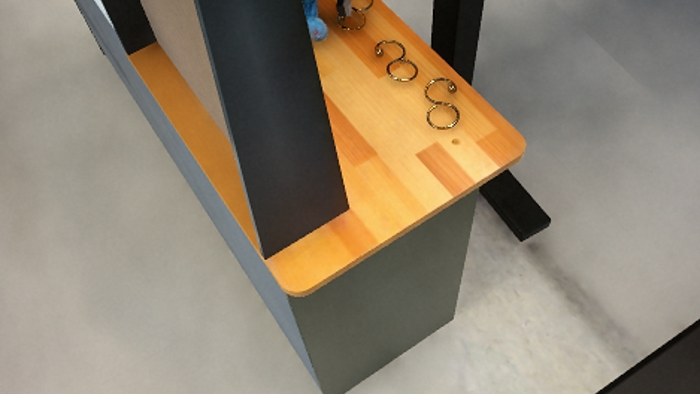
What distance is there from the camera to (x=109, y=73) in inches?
62.28

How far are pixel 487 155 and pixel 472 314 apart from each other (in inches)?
23.03

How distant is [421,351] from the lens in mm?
1175

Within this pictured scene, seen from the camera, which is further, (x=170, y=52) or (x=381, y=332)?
(x=381, y=332)

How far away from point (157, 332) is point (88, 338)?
0.131m

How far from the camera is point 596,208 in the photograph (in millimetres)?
1305

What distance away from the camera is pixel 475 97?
0.729 metres

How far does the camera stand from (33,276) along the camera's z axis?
130.3 centimetres

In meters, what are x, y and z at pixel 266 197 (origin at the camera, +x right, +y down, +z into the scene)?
(-0.071, 0.001, 0.559)

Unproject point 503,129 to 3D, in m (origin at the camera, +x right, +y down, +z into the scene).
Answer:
(0.164, -0.073, 0.704)

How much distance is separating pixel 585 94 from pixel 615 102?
64 millimetres

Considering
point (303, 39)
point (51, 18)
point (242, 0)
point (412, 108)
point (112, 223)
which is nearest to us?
point (242, 0)

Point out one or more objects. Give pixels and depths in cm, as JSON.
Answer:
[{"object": "metal hook", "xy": [452, 85], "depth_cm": 72.5}, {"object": "curved metal wire", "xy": [381, 54], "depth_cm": 76.1}]

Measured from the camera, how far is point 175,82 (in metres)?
0.769

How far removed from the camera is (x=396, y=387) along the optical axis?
114.4cm

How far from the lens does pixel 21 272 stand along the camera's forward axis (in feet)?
4.299

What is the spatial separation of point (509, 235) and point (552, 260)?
9.4cm

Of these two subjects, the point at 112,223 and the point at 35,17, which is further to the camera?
the point at 35,17
